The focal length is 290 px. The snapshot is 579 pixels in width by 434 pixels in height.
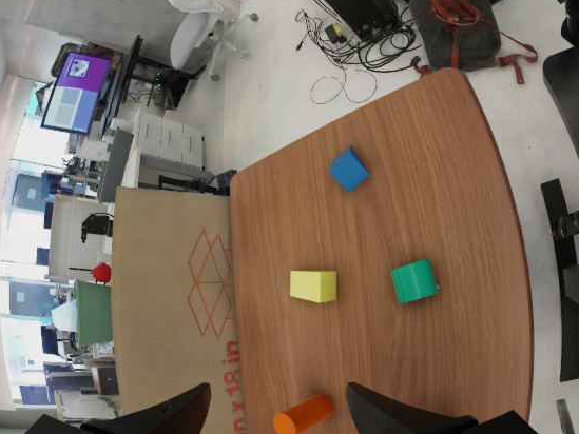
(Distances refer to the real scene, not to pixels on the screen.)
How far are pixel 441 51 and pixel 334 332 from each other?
3.411 feet

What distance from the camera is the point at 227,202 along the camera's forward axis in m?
0.431

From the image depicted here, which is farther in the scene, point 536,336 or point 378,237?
point 536,336

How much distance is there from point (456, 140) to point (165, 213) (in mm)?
358

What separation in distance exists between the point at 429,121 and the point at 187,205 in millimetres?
326

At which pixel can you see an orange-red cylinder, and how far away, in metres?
(301,415), 0.222 metres

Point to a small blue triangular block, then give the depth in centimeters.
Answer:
(346, 176), 27.2 centimeters

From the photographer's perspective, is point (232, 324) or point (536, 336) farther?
point (536, 336)

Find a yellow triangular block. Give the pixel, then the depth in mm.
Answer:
(304, 282), 284 mm

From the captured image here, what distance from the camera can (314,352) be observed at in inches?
11.06

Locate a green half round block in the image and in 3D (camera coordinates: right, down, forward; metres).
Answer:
[418,287], at (0.101, 0.055, 0.205)

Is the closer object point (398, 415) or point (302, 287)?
point (398, 415)

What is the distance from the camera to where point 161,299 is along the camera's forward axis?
34.1cm

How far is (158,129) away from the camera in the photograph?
1739 mm

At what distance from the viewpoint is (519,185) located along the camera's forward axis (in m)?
0.705

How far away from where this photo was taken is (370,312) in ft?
0.809

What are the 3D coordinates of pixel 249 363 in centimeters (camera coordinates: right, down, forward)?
(-5.1, 19.6, 34.6)

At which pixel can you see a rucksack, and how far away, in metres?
[467,40], 0.732 metres

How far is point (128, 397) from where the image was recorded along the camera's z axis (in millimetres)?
278

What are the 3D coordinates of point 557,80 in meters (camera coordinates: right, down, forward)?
(0.263, -0.128, 0.170)

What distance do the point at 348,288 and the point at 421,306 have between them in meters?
0.074

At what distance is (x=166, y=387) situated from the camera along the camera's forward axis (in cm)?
31.0
